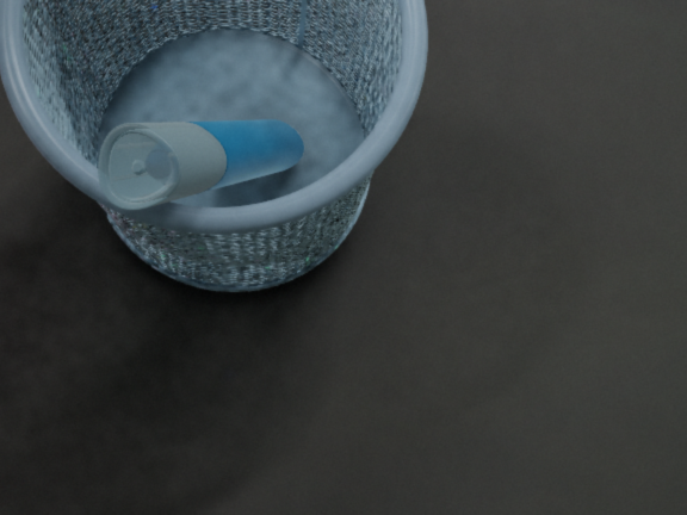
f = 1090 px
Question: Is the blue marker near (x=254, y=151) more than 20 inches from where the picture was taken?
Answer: nope

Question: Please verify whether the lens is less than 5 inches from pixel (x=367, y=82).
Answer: nope

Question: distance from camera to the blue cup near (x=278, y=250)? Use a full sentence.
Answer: Relative to the camera, the blue cup near (x=278, y=250) sits at a depth of 10.6 inches.

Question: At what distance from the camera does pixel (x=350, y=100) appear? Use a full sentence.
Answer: The camera sees pixel (x=350, y=100) at a depth of 13.0 inches.

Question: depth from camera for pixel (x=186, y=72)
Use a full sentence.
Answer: Pixel (x=186, y=72) lies at roughly 12.9 inches from the camera.

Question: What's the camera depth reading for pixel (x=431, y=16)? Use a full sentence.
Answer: Judging by eye, pixel (x=431, y=16) is 13.5 inches from the camera.

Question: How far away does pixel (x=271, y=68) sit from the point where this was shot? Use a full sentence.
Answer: The camera is separated from pixel (x=271, y=68) by 13.0 inches.

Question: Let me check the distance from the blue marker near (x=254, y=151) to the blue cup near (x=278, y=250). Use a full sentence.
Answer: The segment joining the blue marker near (x=254, y=151) and the blue cup near (x=278, y=250) has a length of 1.1 inches.

